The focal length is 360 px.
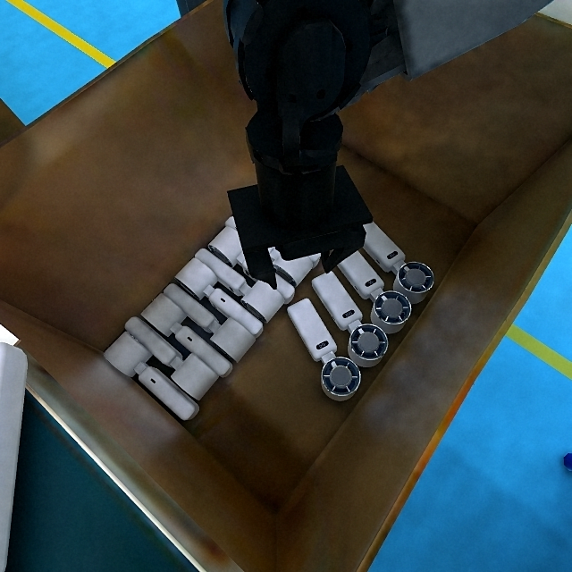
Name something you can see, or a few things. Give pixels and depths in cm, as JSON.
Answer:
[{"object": "packed white fan", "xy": [273, 299], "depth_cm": 56.8}]

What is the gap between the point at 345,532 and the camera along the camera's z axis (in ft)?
0.86

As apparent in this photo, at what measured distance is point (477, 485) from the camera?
784mm

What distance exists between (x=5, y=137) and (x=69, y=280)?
2.412 ft

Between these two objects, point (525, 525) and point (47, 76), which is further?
point (47, 76)

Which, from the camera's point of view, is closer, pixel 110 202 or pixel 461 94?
pixel 110 202

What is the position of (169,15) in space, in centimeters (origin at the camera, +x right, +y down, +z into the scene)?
(-42.3, -98.1, 131.3)

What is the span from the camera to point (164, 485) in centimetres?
30.9

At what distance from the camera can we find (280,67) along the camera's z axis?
0.544ft

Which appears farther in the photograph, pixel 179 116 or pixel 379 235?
pixel 379 235

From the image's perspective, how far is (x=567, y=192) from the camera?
1.030ft

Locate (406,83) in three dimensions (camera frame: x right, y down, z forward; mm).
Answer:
(174, -293, 524)

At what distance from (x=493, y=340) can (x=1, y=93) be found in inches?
62.54

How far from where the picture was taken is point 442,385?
0.894ft

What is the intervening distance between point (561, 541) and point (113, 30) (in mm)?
1940

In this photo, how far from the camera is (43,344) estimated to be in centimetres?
35.9

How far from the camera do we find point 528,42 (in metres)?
0.39

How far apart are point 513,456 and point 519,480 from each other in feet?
0.16
